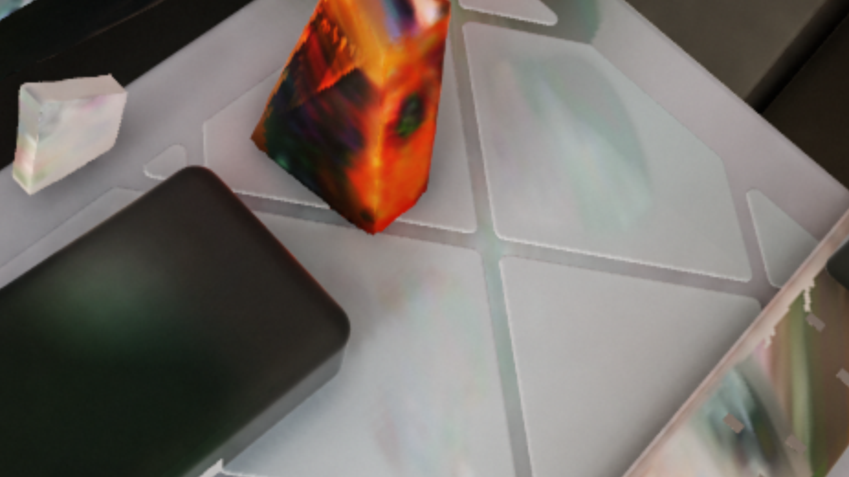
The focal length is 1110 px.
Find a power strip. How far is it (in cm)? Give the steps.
Position in the image: (714, 452)
Endpoints: (719, 362), (841, 456)
Span in pixels = sqrt((841 - 719)^2 + (456 - 362)^2) = 154 px
Physical span: about 5.3 cm
Depth = focal length * physical span / span in pixels = 1110 * 5.3 / 154 = 38.2 cm
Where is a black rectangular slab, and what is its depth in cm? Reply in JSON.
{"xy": [41, 439], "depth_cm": 32.8}
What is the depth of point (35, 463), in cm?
32.5
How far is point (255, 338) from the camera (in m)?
0.352
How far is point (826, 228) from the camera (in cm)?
46.3
